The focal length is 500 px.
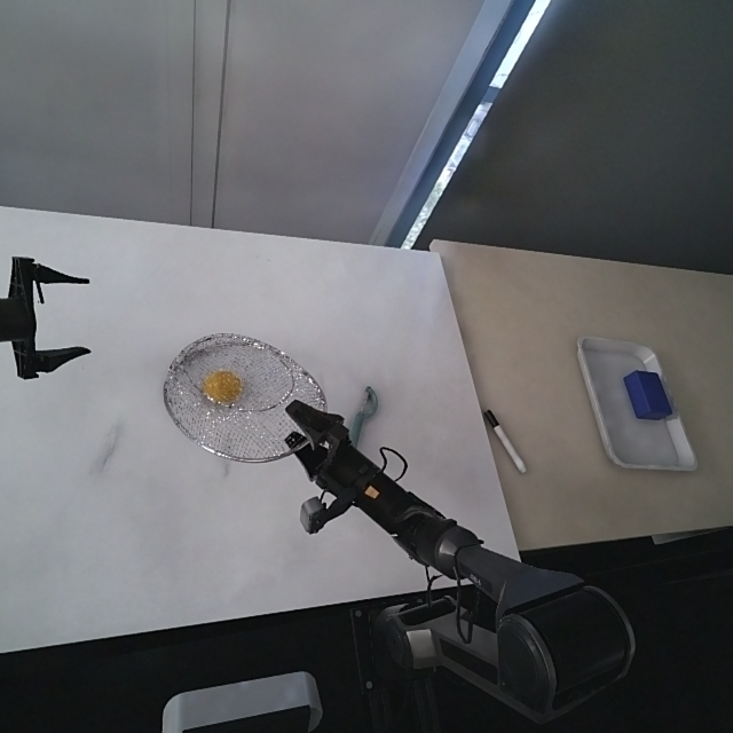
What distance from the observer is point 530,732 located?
4.852 feet

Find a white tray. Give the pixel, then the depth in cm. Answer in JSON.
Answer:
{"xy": [639, 446], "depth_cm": 114.6}

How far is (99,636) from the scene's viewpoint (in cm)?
67.2

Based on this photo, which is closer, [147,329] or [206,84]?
[147,329]

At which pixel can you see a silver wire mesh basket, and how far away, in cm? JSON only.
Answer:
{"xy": [245, 460], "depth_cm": 71.7}

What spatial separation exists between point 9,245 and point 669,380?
4.878 ft

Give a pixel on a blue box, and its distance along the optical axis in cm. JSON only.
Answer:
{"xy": [644, 402], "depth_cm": 116.4}

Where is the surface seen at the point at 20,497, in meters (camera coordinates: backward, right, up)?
(-0.719, -0.496, -0.188)

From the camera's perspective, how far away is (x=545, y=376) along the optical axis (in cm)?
116.3

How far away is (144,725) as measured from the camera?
25.08 inches

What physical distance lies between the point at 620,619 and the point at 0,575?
2.445ft

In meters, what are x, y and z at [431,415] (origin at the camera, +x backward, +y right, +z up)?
(-1.001, 0.129, -0.097)

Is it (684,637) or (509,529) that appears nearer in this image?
(509,529)

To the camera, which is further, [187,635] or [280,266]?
[187,635]

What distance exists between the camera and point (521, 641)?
393 millimetres

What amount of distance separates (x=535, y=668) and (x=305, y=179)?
1.414 m

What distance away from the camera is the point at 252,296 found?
39.52 inches

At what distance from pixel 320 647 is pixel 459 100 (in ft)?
4.320

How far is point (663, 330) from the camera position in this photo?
138.0 cm

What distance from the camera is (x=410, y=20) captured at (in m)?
1.144
